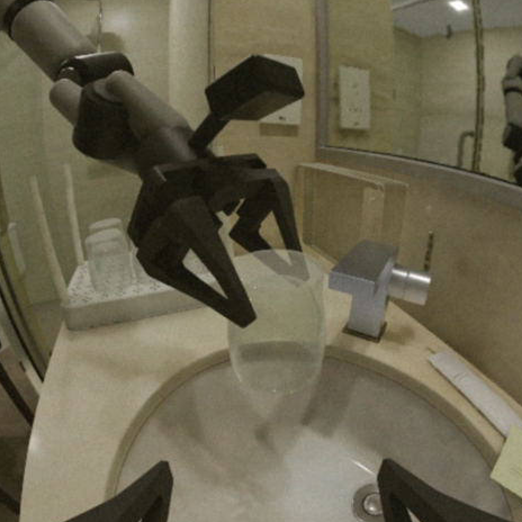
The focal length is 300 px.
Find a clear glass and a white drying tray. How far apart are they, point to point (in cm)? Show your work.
Clear glass: pixel (297, 287), depth: about 16.4 cm
White drying tray: pixel (146, 305), depth: about 41.9 cm
Gap in the image plane: about 20.0 cm
Depth gap = 41.9 - 16.4 = 25.5 cm
Total distance = sqrt(gap in the image plane^2 + depth gap^2) = sqrt(20.0^2 + 25.5^2) = 32.4 cm
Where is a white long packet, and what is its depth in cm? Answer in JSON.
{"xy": [460, 381], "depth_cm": 28.0}
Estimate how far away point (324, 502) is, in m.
0.302
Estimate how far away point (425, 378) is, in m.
0.303
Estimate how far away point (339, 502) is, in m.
0.301
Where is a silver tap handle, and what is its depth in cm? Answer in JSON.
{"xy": [404, 287], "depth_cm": 32.5}
